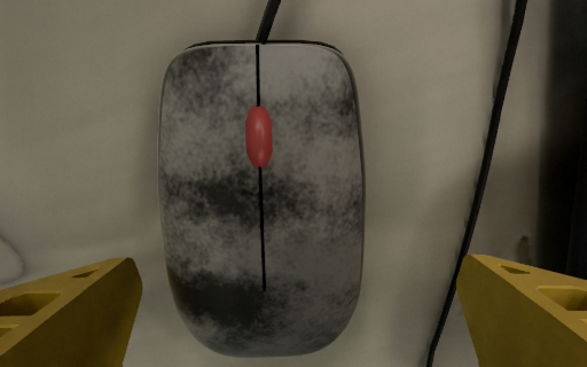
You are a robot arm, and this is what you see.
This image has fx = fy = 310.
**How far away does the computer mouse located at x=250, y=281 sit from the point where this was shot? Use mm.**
80 millimetres.

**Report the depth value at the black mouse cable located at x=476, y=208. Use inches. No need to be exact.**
4 inches.

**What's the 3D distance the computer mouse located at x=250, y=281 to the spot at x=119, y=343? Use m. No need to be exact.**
0.04 metres.

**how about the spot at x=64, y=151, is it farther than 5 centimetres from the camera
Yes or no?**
Yes.

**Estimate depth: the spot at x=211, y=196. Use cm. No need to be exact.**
7 centimetres.

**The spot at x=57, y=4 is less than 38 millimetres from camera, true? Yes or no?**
No.

